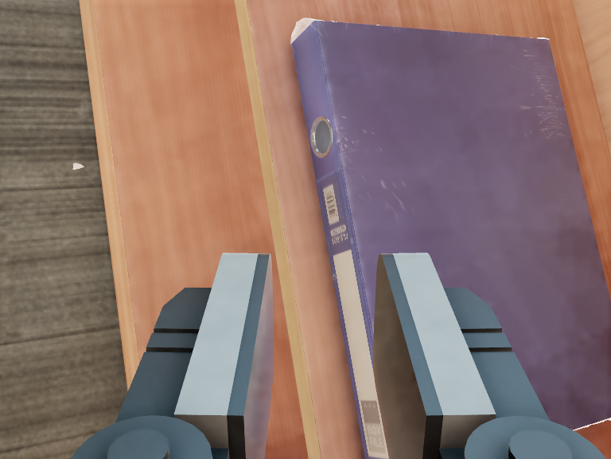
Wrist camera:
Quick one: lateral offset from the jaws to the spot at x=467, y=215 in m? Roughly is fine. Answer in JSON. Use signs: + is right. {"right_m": 0.12}
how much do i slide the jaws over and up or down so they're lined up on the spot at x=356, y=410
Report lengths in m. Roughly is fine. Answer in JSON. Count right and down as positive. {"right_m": 0.03, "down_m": 0.26}
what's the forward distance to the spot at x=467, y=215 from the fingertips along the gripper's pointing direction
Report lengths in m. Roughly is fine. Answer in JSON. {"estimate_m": 0.38}
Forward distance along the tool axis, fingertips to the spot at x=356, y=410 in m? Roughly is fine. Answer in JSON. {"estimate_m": 0.29}
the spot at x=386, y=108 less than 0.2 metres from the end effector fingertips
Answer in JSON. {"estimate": false}
